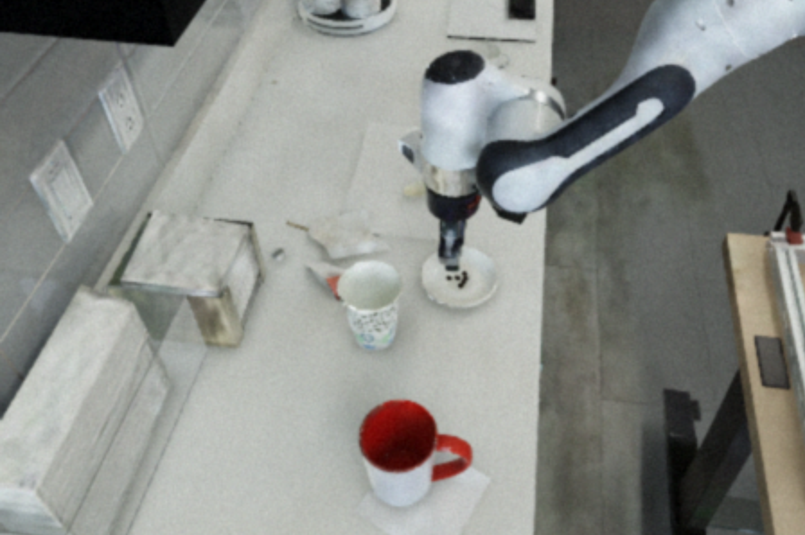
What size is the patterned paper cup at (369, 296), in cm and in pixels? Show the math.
Physical size ≈ 12.9 cm
Edges: (369, 260), (369, 350)
Size in the image = 350 − 260 = 90 px
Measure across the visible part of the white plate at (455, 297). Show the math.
Physical size ≈ 11.9 cm
Edges: (420, 276), (497, 276)
Size in the image = 497 − 420 = 77 px
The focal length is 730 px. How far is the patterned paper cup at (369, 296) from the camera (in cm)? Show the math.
Distance from the camera = focal length × physical size ÷ size in the image = 730 × 12.9 ÷ 90 = 104.6 cm
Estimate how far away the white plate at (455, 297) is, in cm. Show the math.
Distance from the camera = focal length × physical size ÷ size in the image = 730 × 11.9 ÷ 77 = 112.8 cm
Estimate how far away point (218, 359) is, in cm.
102.5
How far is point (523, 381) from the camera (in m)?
1.013
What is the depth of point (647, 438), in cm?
188.8
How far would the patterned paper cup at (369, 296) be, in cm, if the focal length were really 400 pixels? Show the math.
Distance from the camera = focal length × physical size ÷ size in the image = 400 × 12.9 ÷ 90 = 57.3 cm
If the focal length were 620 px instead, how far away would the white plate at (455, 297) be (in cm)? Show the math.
Distance from the camera = focal length × physical size ÷ size in the image = 620 × 11.9 ÷ 77 = 95.8 cm
